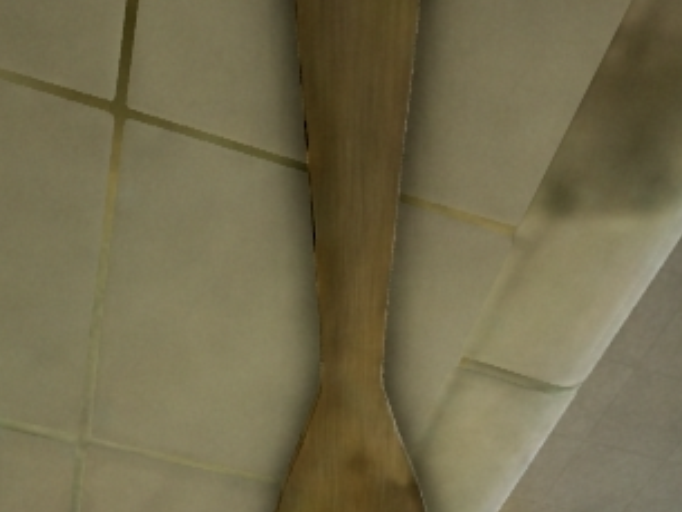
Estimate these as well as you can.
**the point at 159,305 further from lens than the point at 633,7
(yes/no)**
Yes

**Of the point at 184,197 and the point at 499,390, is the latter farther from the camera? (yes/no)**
Yes

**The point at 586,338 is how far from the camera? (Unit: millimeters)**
175 mm

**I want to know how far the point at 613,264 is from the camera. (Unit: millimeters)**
166 mm

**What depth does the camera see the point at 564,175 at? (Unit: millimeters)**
157 mm

